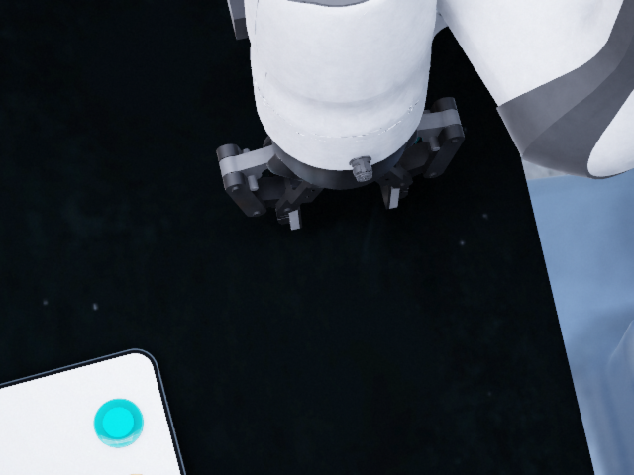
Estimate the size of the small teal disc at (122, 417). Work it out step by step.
Actual size ~ 2.9 cm
Opposite edges: (101, 440), (136, 404)
Apparent size = sqrt((136 - 101)**2 + (440 - 404)**2) = 50 px
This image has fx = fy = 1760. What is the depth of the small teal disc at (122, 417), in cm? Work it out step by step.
Distance = focal length * actual size / apparent size = 1760 * 2.9 / 50 = 102.1 cm
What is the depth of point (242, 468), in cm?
103.9
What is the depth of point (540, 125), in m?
0.76
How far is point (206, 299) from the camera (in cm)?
107.3
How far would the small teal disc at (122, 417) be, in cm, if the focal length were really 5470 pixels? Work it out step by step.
Distance = focal length * actual size / apparent size = 5470 * 2.9 / 50 = 317.3 cm
